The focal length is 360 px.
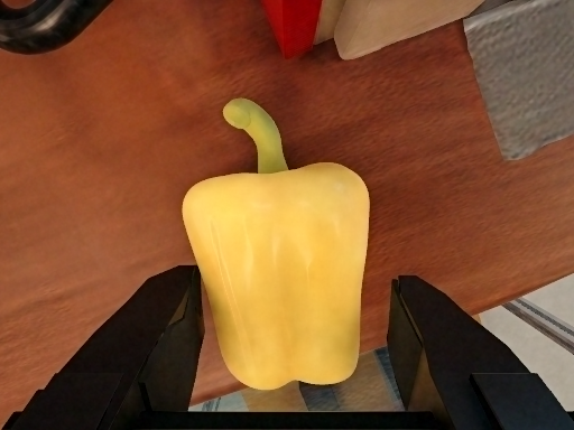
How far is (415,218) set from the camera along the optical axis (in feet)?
0.387

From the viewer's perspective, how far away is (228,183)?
3.06 inches

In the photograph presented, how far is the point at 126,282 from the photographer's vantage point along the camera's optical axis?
0.121 meters

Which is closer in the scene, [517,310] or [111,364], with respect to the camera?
[111,364]

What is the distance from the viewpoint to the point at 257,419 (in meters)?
0.061

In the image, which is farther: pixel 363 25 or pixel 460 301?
pixel 460 301

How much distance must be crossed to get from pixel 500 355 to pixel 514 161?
2.89 inches

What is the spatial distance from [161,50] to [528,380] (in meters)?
0.121

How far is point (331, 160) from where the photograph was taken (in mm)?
115

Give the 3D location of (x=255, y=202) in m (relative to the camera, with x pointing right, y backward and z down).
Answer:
(-0.007, -0.075, -0.003)

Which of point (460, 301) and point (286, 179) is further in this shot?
point (460, 301)

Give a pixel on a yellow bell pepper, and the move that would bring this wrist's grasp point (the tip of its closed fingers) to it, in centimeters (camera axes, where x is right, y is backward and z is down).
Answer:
(261, 239), offset (-0.7, 2.4, -1.7)

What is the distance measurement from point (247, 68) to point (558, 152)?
103 mm

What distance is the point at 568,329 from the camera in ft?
1.374

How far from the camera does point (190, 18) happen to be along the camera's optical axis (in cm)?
10.8

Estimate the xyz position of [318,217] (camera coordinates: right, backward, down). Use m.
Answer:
(0.007, -0.074, 0.001)

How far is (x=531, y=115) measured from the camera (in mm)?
113
